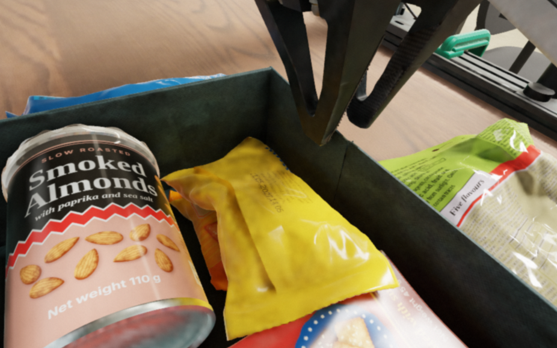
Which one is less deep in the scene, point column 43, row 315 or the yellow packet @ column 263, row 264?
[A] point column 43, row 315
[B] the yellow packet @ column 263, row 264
[A]
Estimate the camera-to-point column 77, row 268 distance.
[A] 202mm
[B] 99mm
[B]
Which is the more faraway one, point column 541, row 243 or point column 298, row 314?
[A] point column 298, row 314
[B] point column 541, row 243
[B]
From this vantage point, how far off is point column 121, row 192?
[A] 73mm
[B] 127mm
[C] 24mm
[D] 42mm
[B]
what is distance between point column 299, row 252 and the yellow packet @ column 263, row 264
15mm
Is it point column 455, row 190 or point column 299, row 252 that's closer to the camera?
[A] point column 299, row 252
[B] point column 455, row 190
[A]
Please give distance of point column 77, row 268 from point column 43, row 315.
15mm
